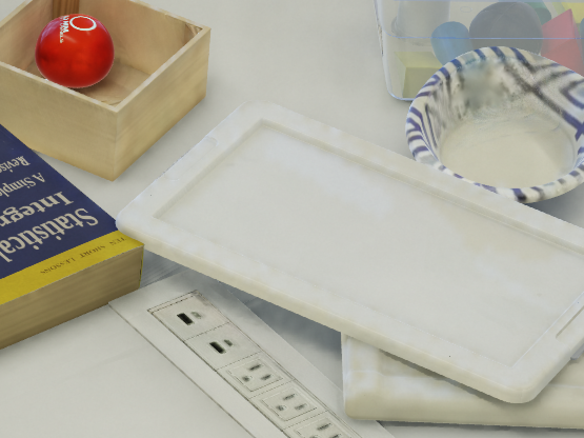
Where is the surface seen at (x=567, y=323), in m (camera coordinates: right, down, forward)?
(0.191, 0.073, 3.260)

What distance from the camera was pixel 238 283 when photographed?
128.70 inches

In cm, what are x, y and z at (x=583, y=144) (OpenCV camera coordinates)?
(21.4, -5.4, 344.5)

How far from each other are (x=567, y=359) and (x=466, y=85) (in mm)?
313

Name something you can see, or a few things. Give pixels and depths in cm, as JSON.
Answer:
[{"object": "white plastic lid", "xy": [314, 202], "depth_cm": 335.7}, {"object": "table power sockets", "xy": [195, 323], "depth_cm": 329.1}]

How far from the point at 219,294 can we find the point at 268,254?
49mm

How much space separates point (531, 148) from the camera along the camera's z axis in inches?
136.41

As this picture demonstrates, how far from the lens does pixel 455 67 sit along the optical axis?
11.375ft

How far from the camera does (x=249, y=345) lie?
3.27 m

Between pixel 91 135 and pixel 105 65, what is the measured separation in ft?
0.32

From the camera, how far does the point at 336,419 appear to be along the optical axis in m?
3.22

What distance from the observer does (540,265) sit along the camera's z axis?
3322mm

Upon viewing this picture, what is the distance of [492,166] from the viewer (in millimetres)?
3452

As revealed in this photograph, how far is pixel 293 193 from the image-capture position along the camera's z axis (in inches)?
132.43

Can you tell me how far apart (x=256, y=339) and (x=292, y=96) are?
0.981 feet
